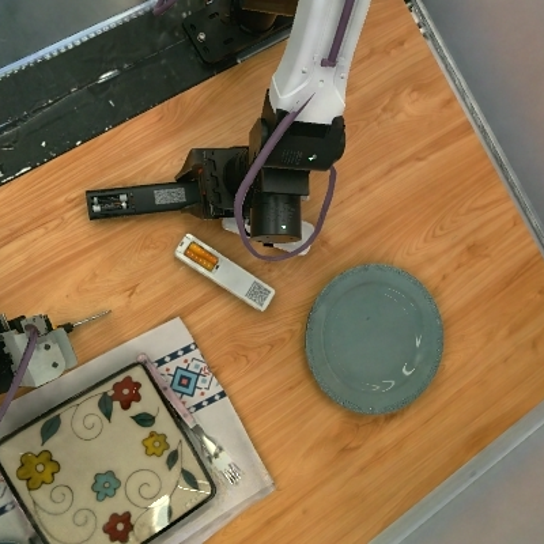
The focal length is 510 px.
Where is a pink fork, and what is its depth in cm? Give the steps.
Location: (208, 445)
Endpoints: (141, 353), (213, 451)
Span in the image = √((213 − 141)² + (451 − 353)²) = 122 px
Real span ≈ 17.0 cm
Depth = focal length × real span ÷ span in the image = 510 × 17.0 ÷ 122 = 71.1 cm
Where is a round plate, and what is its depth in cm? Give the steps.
Location: (367, 314)
Endpoints: (374, 263), (374, 414)
Span in the image = 414 − 263 = 151 px
Real span ≈ 22.2 cm
Depth = focal length × real span ÷ span in the image = 510 × 22.2 ÷ 151 = 75.0 cm
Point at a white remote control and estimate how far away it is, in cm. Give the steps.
Location: (226, 276)
Endpoints: (180, 243), (269, 302)
Span in the image = √((269 − 180)² + (302 − 243)²) = 107 px
Real span ≈ 14.8 cm
Depth = focal length × real span ÷ span in the image = 510 × 14.8 ÷ 107 = 70.5 cm
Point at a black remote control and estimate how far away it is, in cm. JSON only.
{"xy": [185, 191], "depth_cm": 70.5}
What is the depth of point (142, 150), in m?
0.710
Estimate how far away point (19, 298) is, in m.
0.667
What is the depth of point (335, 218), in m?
0.773
